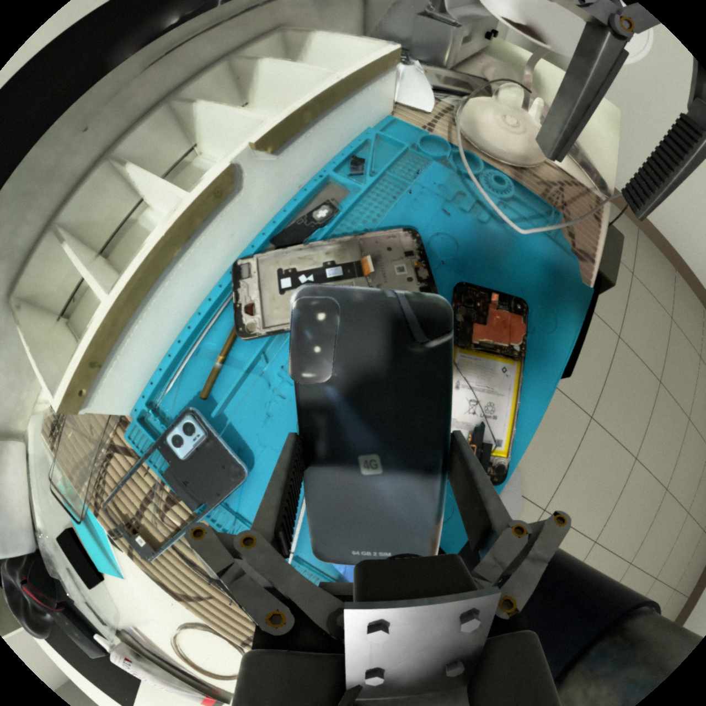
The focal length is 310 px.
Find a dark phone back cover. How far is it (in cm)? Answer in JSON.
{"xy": [352, 370], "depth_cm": 14.6}
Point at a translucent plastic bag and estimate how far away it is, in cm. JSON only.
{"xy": [39, 471], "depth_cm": 22.1}
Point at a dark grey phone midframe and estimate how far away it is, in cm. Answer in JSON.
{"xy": [203, 470], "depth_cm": 21.3}
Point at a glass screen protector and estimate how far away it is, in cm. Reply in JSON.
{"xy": [74, 479], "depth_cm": 21.9}
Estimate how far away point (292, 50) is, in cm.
25.7
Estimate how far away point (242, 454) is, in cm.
22.9
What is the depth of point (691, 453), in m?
0.877
